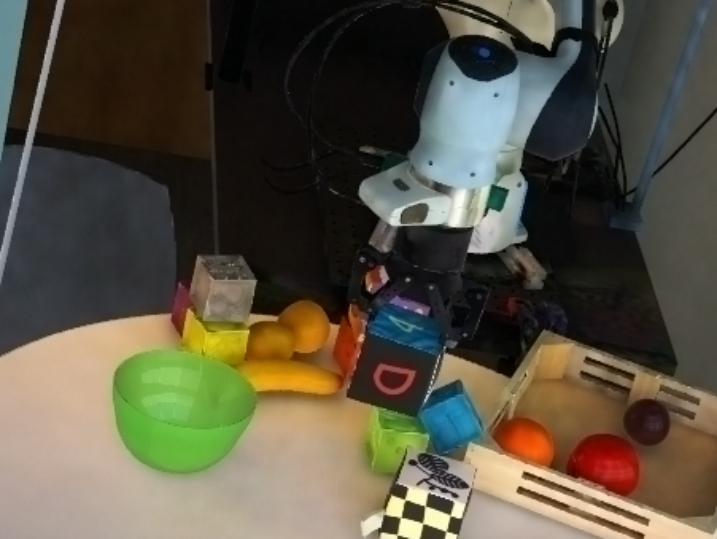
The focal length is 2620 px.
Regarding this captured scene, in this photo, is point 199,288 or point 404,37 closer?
point 199,288

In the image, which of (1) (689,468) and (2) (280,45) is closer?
(1) (689,468)

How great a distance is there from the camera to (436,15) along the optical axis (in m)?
3.89

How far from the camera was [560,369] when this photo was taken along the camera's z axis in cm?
310.5

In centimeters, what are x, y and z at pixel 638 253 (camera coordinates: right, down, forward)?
(37.8, -2.2, 354.4)

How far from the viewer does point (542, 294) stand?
3349 mm

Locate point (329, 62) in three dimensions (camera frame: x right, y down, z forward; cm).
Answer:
(-4.2, -30.5, 385.6)

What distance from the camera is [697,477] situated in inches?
117.49

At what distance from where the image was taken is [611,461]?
285.1 centimetres

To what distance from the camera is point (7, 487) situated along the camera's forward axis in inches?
105.67

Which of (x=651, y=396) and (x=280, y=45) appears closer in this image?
(x=651, y=396)

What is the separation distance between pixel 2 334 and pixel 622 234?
39.91 inches

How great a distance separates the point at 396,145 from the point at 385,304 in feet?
2.99

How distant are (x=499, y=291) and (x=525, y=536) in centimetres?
57.7

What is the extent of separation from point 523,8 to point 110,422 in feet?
2.49

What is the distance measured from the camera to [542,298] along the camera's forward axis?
131.55 inches

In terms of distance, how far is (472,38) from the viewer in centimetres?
258.0
